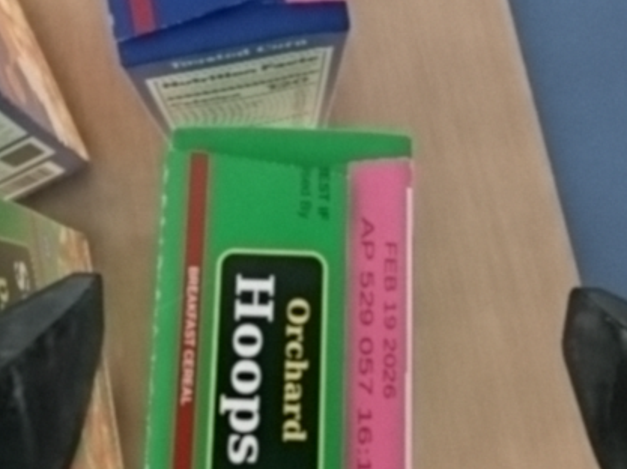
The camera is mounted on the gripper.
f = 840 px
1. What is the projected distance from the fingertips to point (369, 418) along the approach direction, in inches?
About 0.8 in.
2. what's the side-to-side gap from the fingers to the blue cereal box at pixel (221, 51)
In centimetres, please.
Left 1.8 cm.
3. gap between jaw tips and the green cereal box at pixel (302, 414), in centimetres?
About 3.4 cm.
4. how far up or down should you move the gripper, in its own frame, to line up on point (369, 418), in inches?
Down 1.2 in.
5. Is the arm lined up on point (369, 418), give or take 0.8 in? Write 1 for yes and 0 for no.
0
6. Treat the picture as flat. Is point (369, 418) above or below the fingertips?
Below.
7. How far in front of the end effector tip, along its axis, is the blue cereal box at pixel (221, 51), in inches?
About 2.1 in.
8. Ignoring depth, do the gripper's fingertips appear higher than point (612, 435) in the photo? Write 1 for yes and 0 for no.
1.
